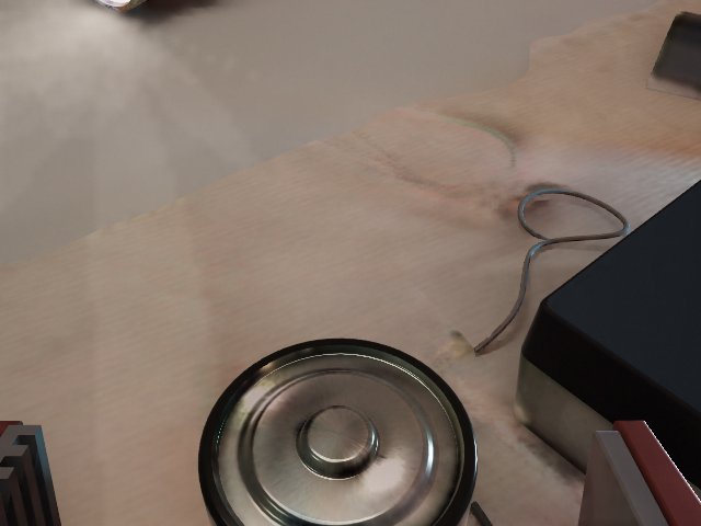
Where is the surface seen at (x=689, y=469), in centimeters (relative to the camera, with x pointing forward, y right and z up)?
(12.1, 5.5, -3.3)

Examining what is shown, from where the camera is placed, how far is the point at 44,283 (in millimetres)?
184

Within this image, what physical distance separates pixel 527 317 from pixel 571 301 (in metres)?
0.043

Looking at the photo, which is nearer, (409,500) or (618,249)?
(409,500)

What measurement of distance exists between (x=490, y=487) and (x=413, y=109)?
0.132 metres

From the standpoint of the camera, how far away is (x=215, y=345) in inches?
6.67

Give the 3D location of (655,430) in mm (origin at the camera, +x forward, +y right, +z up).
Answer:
(123, 50, -27)

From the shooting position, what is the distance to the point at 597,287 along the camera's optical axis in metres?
0.135

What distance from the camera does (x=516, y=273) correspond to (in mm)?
186

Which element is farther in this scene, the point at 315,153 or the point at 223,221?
the point at 315,153

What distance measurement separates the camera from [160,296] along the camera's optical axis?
7.10 inches

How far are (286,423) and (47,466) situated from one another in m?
0.033

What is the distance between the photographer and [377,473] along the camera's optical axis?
0.082 m

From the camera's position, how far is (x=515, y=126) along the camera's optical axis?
0.232m

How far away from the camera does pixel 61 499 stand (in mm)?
142

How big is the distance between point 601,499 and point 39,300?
0.138 m
